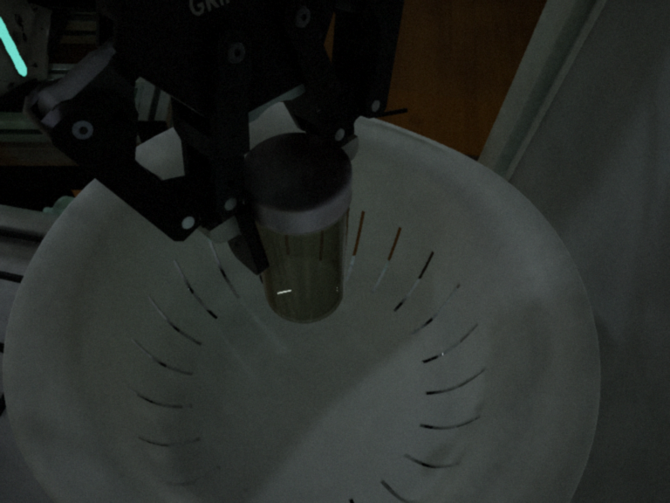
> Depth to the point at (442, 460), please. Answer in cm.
29.1
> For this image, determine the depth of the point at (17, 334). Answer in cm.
21.6
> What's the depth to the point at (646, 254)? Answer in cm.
24.6
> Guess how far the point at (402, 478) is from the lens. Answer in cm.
30.6
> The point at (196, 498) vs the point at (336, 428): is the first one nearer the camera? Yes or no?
yes
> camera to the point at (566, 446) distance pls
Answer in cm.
20.3
